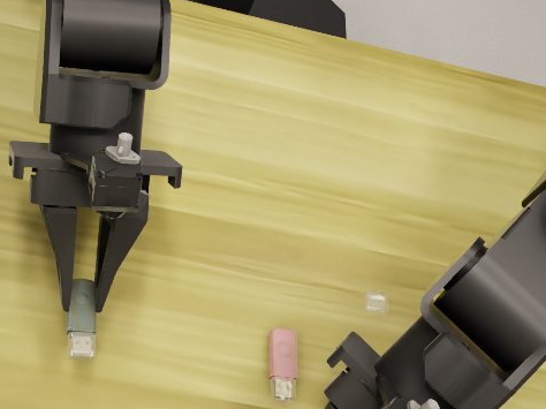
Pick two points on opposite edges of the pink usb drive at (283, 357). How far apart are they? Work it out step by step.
Real size ≈ 3.6 cm
Edge pixels: (283, 328), (283, 377)
Size in pixels = 377 - 328 = 49 px
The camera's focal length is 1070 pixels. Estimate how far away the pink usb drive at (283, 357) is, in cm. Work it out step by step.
Distance = focal length * real size / size in pixels = 1070 * 3.6 / 49 = 78.6 cm
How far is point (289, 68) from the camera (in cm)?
87.3
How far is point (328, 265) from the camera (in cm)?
79.4
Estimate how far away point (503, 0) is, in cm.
202.3
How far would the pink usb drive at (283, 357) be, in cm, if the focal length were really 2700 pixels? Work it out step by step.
Distance = focal length * real size / size in pixels = 2700 * 3.6 / 49 = 198.4 cm
